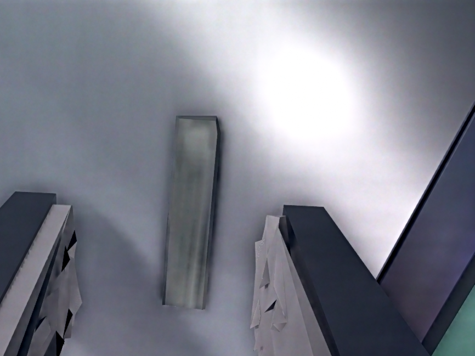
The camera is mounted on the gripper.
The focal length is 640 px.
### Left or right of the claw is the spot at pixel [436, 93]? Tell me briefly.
Looks like right.

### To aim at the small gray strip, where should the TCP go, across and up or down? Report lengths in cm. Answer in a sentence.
You'd go 0.2 cm to the right and 0.3 cm up.

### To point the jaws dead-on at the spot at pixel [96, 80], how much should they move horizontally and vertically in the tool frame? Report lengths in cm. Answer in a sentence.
Go 0.8 cm to the left and 1.9 cm up.

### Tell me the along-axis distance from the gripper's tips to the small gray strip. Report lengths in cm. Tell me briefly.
0.8 cm in the pointing direction.

